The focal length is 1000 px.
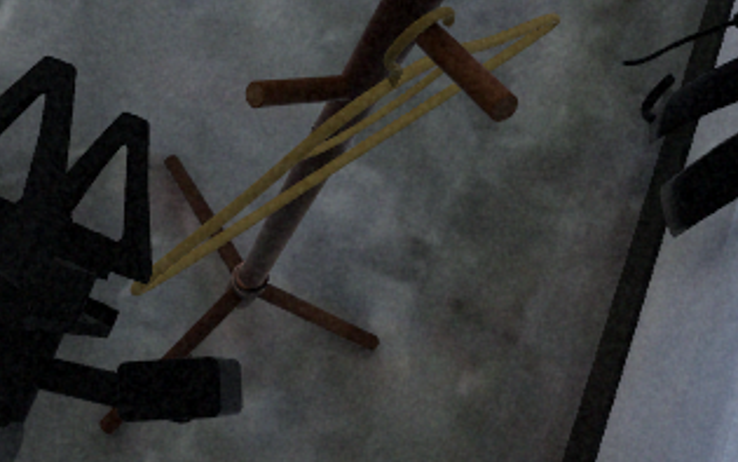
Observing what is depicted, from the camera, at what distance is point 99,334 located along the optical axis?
449 millimetres

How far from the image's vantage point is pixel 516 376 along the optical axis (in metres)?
1.54

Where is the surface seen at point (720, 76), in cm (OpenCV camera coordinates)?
(43.9, -20.0, 132.6)

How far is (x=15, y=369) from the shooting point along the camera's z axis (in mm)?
400

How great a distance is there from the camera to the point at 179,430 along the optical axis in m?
1.39

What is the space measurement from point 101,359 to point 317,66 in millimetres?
568

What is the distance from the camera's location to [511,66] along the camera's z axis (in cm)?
168.0

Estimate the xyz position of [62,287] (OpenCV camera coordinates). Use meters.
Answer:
(-0.123, 0.023, 0.394)

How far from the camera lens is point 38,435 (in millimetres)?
1340

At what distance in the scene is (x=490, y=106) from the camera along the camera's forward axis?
534 mm

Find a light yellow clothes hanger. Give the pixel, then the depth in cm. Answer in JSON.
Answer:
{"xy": [167, 268], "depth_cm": 69.3}

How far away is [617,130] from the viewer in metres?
1.70
